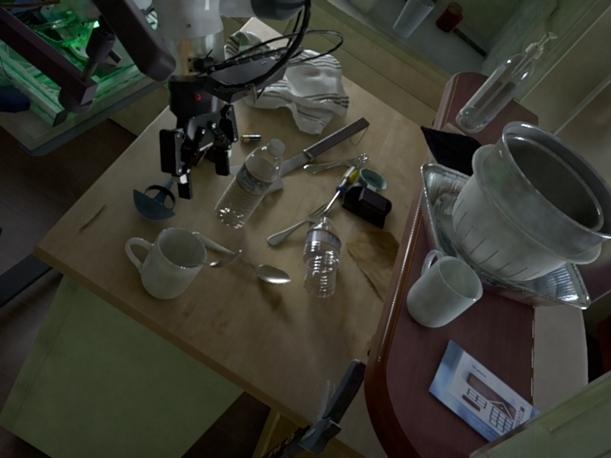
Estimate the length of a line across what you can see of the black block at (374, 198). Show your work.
Physical size: about 10.2 cm
Endpoints: (351, 185), (391, 207)
Size in pixels = sqrt((391 - 351)^2 + (207 - 185)^2) = 46 px
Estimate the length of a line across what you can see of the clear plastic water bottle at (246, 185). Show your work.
Physical size: about 6.2 cm
Endpoints: (234, 177), (263, 196)
Size in pixels = sqrt((263 - 234)^2 + (196 - 177)^2) = 35 px
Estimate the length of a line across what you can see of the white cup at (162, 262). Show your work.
Physical size: about 10.8 cm
Endpoints: (141, 274), (201, 242)
Size in pixels = sqrt((201 - 141)^2 + (274 - 242)^2) = 68 px
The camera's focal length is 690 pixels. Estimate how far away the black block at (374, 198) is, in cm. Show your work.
Depth = focal length * physical size / size in pixels = 690 * 10.2 / 46 = 153.0 cm
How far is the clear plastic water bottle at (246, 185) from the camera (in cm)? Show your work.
Depth = focal length * physical size / size in pixels = 690 * 6.2 / 35 = 122.2 cm
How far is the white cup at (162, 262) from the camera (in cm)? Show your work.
Depth = focal length * physical size / size in pixels = 690 * 10.8 / 68 = 109.6 cm
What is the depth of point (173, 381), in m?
1.347
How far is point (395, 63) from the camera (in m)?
2.233
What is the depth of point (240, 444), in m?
2.080
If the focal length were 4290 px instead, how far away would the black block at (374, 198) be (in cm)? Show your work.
Depth = focal length * physical size / size in pixels = 4290 * 10.2 / 46 = 951.3 cm
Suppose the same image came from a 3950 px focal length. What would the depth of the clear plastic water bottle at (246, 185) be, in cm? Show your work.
Depth = focal length * physical size / size in pixels = 3950 * 6.2 / 35 = 699.7 cm
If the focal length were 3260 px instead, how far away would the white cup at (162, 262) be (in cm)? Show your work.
Depth = focal length * physical size / size in pixels = 3260 * 10.8 / 68 = 517.8 cm
